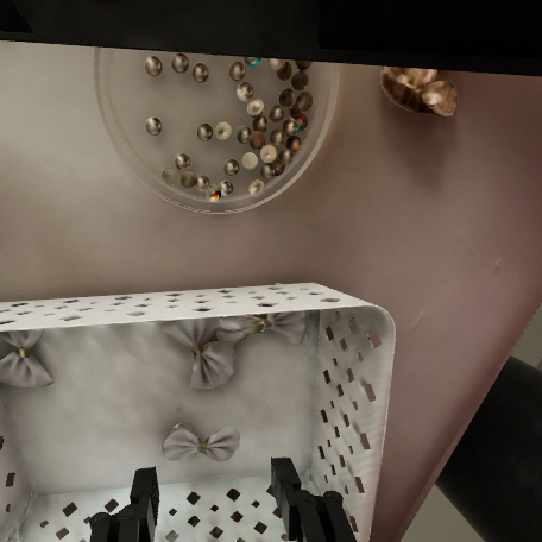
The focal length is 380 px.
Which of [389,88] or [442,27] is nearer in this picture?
[442,27]

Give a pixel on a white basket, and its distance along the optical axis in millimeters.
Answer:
(111,417), 185 millimeters

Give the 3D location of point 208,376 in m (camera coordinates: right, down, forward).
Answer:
(-0.034, 0.057, 0.187)

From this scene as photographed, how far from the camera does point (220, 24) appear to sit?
0.02 metres

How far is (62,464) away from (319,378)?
0.502 feet

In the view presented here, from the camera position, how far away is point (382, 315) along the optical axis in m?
0.14

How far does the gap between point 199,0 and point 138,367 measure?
0.19 meters

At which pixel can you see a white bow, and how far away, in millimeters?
(4, 371), 164 millimeters

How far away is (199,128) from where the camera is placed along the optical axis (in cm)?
17.1

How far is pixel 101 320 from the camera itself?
120 millimetres

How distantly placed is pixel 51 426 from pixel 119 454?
41 mm

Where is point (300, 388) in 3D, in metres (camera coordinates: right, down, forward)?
(0.014, 0.068, 0.206)

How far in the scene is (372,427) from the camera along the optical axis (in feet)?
0.50

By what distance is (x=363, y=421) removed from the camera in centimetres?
16.1

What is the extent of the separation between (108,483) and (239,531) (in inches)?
3.22

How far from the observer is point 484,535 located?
254mm

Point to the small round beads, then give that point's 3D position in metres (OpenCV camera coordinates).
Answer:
[279, 137], at (0.001, -0.053, 0.178)

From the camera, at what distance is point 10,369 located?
0.16m
